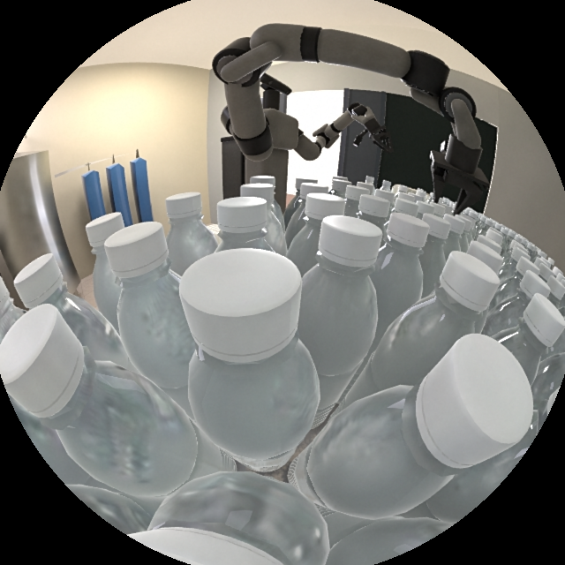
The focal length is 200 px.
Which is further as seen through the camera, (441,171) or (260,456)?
(441,171)

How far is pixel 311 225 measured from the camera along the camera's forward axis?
5.49 inches

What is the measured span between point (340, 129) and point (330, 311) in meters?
0.995

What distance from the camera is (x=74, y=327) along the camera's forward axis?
0.061m

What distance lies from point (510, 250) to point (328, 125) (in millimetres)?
911

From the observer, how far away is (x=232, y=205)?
97mm

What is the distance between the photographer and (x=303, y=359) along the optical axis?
0.061m

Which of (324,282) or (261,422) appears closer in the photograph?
(261,422)

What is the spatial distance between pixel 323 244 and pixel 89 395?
0.098m

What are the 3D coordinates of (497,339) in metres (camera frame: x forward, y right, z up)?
(0.066, 0.122, -0.032)

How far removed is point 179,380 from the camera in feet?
0.285

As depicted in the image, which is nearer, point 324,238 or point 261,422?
point 261,422

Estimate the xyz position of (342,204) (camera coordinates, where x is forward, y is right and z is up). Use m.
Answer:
(0.127, 0.041, 0.053)

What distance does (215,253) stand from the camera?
52 millimetres

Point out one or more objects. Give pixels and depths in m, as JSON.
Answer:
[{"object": "water bottle", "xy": [227, 314], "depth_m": 0.034}]

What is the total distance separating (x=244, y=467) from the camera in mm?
143

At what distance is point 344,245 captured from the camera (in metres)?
0.078

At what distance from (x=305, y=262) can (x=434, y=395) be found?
12.0 cm
